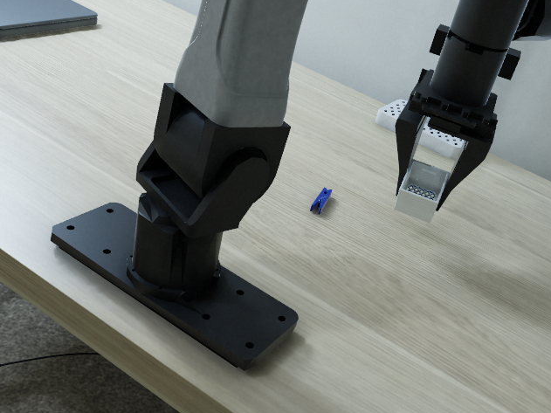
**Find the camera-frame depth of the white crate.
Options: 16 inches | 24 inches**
24 inches

